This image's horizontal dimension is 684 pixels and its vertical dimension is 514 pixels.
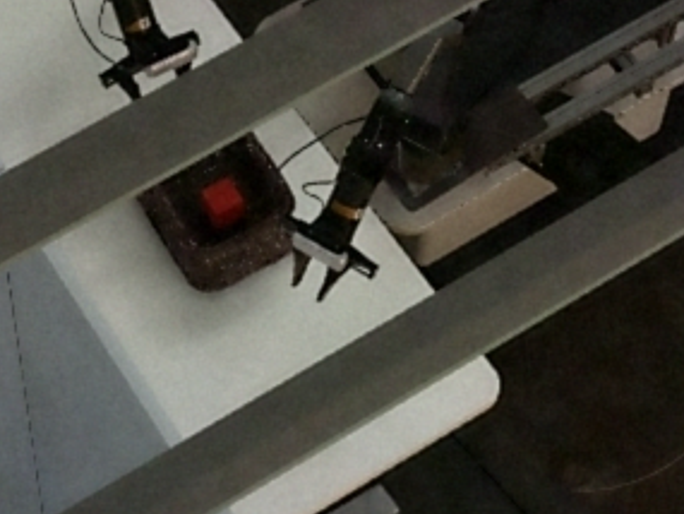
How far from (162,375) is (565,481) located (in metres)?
1.048

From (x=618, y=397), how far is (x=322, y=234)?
50.05 inches

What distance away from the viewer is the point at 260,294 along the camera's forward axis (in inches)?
166.07

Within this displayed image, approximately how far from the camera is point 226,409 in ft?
13.527

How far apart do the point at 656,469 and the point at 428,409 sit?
36.02 inches

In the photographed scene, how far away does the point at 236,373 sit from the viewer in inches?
163.48

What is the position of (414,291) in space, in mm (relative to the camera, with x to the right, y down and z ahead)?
(113, 55, 4230)

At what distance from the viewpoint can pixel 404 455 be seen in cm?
410.6

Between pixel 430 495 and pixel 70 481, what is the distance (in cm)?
132.2

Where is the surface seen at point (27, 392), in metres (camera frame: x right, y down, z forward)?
(-0.429, 0.185, 3.642)

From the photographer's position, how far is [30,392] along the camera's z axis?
11.892 ft

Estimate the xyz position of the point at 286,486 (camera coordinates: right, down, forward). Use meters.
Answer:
(-0.084, 0.348, 4.067)

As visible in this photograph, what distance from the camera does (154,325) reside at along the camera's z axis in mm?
4185

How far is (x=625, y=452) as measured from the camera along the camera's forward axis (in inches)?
194.34

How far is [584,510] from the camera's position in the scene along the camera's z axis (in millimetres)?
4880

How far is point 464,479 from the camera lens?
4.899m
